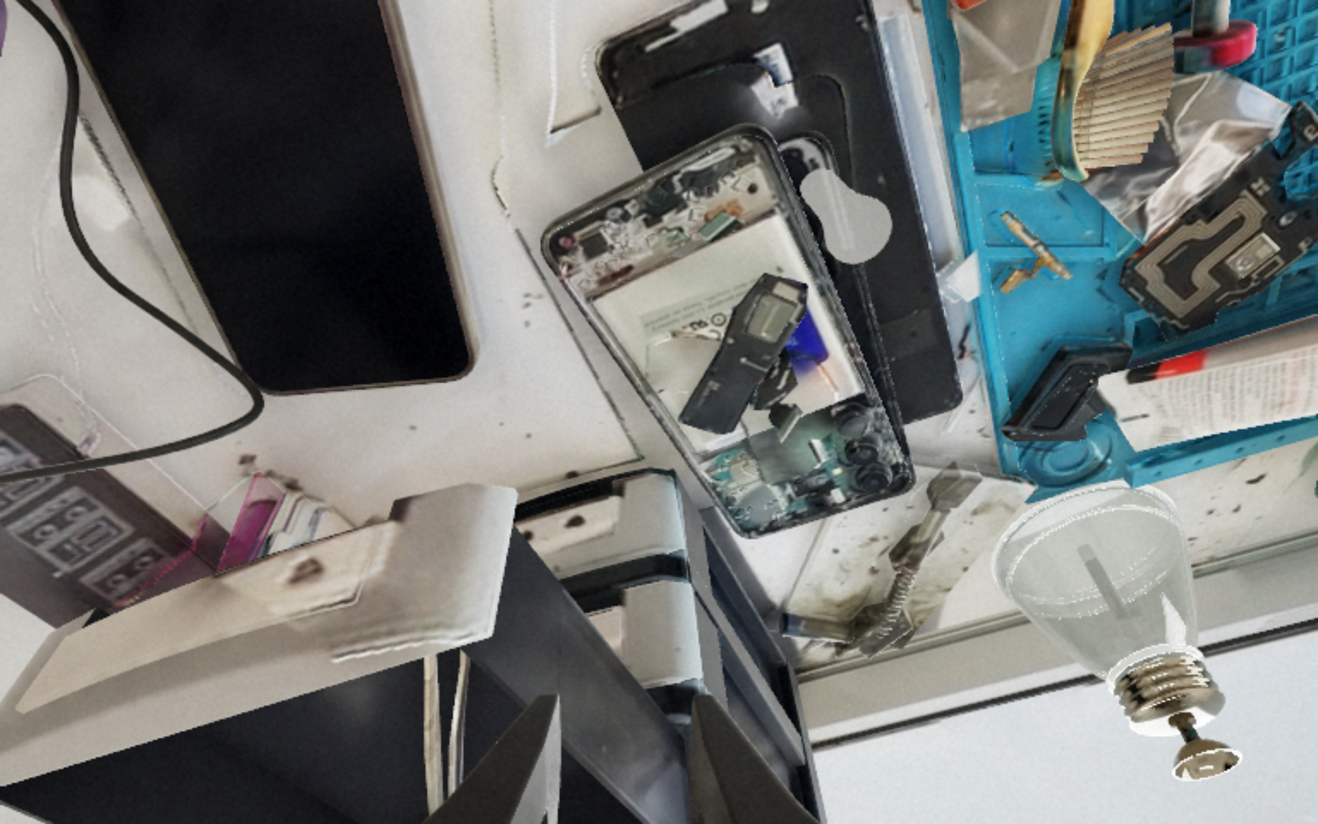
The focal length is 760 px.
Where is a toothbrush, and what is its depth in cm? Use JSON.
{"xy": [1109, 114], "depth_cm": 20.6}
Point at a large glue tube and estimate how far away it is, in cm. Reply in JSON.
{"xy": [1226, 381], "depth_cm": 26.3}
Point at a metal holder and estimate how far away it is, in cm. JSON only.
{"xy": [910, 546], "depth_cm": 32.1}
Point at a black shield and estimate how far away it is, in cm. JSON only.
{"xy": [1183, 289], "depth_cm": 25.4}
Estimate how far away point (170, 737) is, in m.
0.197
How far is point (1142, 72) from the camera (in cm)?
19.8
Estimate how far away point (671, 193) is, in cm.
21.7
